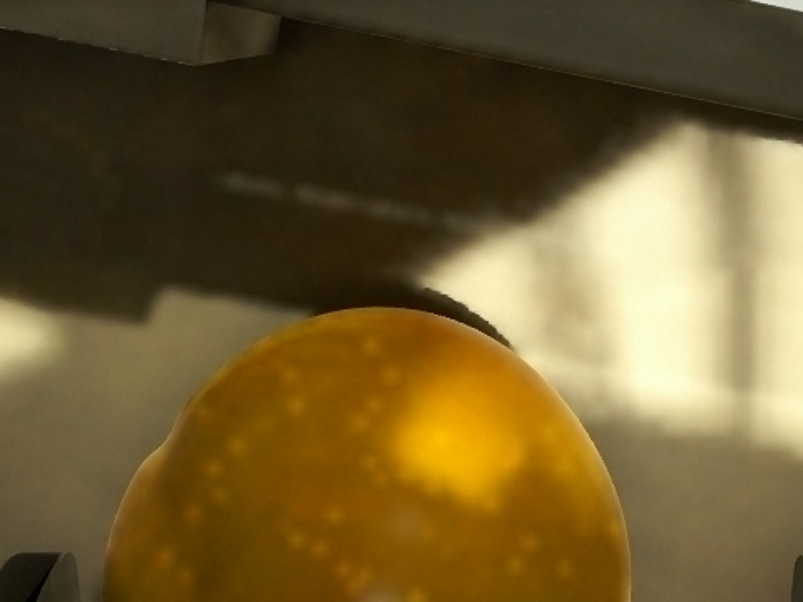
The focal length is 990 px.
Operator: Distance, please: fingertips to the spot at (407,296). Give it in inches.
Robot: About 1.5 inches.
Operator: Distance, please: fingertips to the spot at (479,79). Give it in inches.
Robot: About 2.5 inches.
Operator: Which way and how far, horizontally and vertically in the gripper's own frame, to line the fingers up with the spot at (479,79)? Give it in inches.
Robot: Right 0.2 inches and up 2.4 inches.
